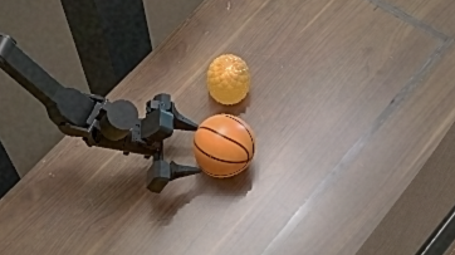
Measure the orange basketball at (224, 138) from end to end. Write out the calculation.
True span ≈ 11.5 cm
Opposite edges: (224, 114), (224, 177)
Apparent span = 177 − 114 = 63 px
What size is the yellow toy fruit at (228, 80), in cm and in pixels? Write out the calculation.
True span ≈ 9.8 cm
Opposite edges: (228, 55), (228, 104)
Apparent span = 104 − 55 = 49 px
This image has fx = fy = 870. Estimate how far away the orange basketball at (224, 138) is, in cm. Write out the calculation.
Depth = focal length × true span / apparent span = 870 × 11.5 / 63 = 158.8 cm
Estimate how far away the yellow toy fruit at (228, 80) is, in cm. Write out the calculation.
Depth = focal length × true span / apparent span = 870 × 9.8 / 49 = 174.0 cm
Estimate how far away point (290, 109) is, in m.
1.721
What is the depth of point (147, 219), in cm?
165.3
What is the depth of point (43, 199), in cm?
170.9
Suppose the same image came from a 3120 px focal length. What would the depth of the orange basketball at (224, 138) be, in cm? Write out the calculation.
Depth = focal length × true span / apparent span = 3120 × 11.5 / 63 = 569.5 cm
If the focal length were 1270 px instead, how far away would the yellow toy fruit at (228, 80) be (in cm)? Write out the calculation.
Depth = focal length × true span / apparent span = 1270 × 9.8 / 49 = 254.0 cm
